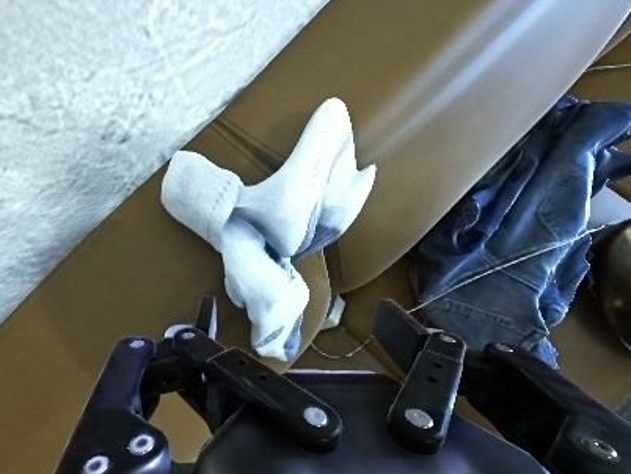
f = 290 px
The camera's distance to pixel (196, 137) comes out to ten inches.
Taking depth into account, pixel (234, 316) and pixel (250, 388) are seven inches apart.
The estimated distance from pixel (196, 137) to pixel (160, 385) is nine inches.
Seen from the camera, pixel (250, 388) lies at a depth of three inches.
Of pixel (234, 316) and pixel (289, 451), the one farther from the camera is pixel (234, 316).
The z-distance from the camera to pixel (165, 138) is nine inches.
